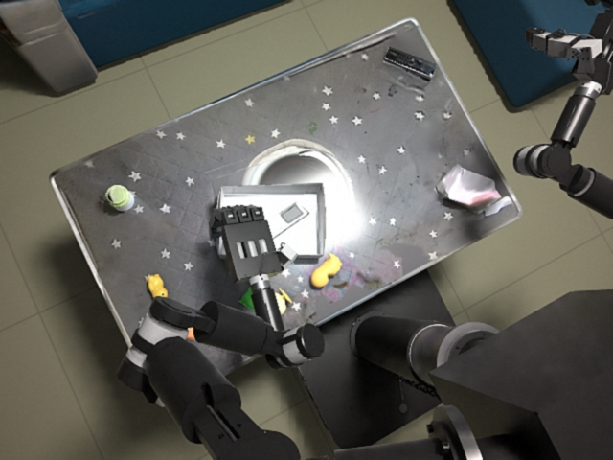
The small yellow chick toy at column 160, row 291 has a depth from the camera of 1.17 meters.
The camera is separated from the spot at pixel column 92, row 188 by 1.23 meters.
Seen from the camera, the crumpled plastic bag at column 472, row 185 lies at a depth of 1.29 meters.
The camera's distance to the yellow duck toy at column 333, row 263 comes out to 1.23 meters.
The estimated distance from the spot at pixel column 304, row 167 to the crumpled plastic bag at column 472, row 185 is 0.47 meters.
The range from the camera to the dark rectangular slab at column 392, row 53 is 1.38 meters.
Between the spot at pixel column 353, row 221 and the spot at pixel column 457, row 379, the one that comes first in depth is the spot at pixel column 457, row 379.
